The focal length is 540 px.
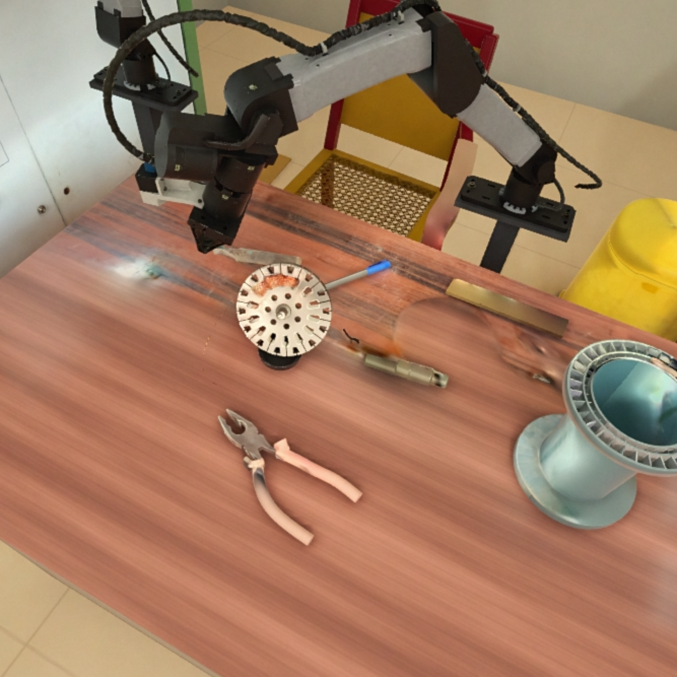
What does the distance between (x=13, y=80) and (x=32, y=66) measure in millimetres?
55

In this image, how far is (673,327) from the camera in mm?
1533

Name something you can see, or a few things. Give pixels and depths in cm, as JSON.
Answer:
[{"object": "large grey blue spool", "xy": [571, 461], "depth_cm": 60.3}, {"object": "slotted disc", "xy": [271, 283], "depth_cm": 70.5}, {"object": "pliers", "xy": [281, 448], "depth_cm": 65.8}, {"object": "flat metal strip", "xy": [491, 303], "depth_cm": 83.9}]

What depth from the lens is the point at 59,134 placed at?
4.109 feet

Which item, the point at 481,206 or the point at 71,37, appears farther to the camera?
the point at 71,37

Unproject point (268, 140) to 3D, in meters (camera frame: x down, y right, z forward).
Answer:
(-0.226, -0.080, 0.622)

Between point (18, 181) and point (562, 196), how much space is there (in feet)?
3.69

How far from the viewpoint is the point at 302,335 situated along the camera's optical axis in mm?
732

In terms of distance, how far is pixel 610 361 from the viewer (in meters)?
0.58

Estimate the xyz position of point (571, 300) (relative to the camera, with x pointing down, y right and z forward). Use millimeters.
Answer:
(-118, 736, 1703)

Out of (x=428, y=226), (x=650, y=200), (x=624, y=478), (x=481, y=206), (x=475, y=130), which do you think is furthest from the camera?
(x=650, y=200)

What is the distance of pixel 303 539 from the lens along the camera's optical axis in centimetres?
59.7

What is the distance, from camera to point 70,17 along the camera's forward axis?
1168mm

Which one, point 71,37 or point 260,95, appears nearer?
point 260,95

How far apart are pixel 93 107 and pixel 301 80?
936 millimetres

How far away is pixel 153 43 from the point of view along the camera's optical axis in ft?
4.65

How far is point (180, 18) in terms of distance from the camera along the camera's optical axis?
0.54 metres

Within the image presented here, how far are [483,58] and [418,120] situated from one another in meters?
0.22
